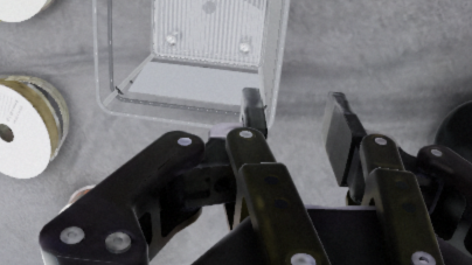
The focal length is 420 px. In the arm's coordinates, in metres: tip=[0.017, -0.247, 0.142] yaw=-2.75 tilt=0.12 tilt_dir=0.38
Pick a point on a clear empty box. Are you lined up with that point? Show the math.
Clear empty box: pixel (174, 35)
Where the gripper would land: (291, 29)
Error right in the picture ≈ -0.079 m
Error up in the picture ≈ -0.006 m
Picture right, in the arm's axes = (cos(yaw), sin(yaw)) = (cos(-2.75), sin(-2.75)) = (-0.924, -0.382)
Picture up, in the arm's axes = (-sin(yaw), cos(yaw)) = (0.382, -0.924)
Move = error right × picture right + error up × picture up = -0.079 × (-0.924, -0.382) + (-0.006) × (0.382, -0.924) = (0.071, 0.036) m
Goal = tip + move = (0.017, -0.247) + (0.071, 0.036) = (0.088, -0.211) m
Length of the move = √(0.071² + 0.036²) = 0.080 m
Lined up (within 0.02 m)? 0.080 ≥ 0.02, so no
